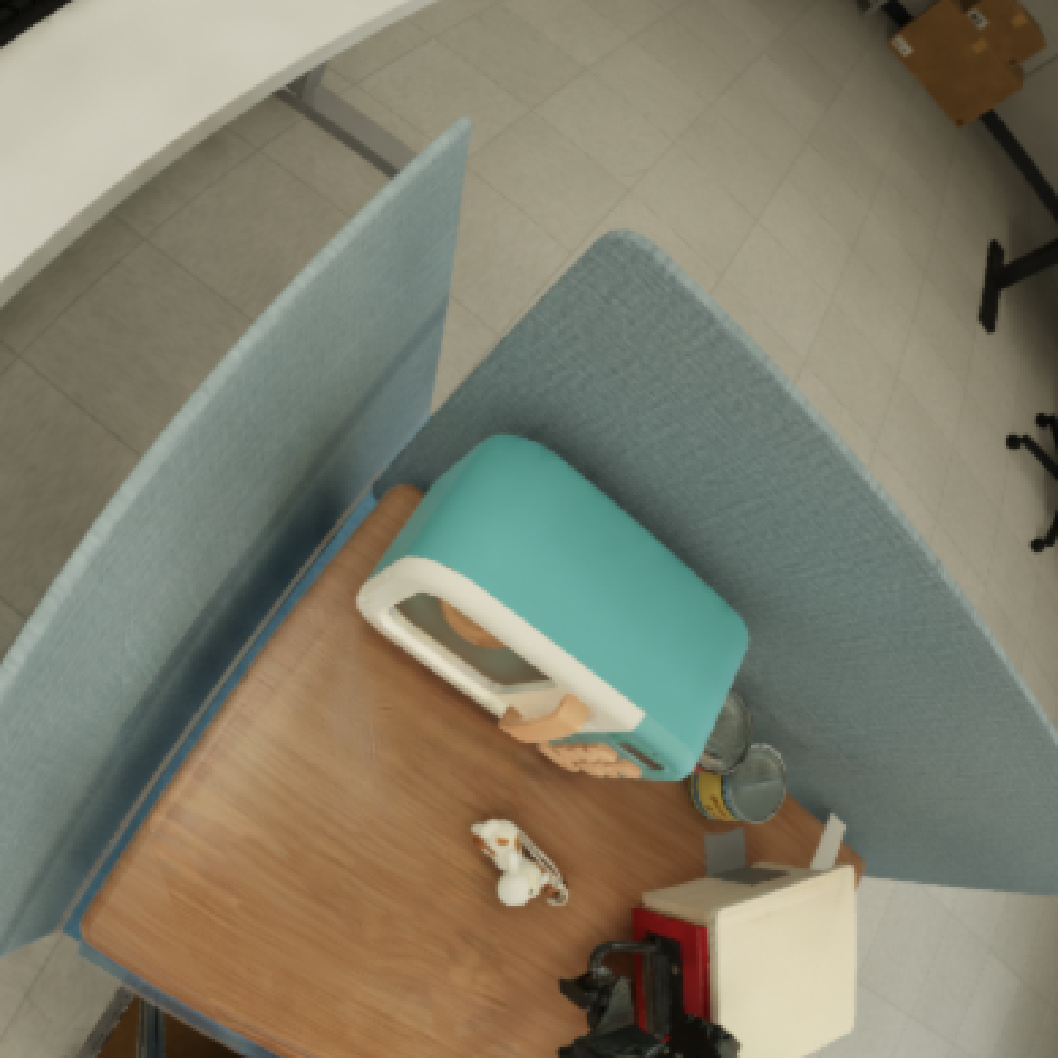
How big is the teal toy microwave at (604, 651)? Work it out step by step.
Physical size ~ 21.7 cm
Edge pixels: (419, 504), (709, 734)
Size in pixels = sqrt((709 - 419)**2 + (734 - 504)**2) = 370 px
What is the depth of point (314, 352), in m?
0.425
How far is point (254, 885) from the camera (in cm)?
45.5
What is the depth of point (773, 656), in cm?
50.8
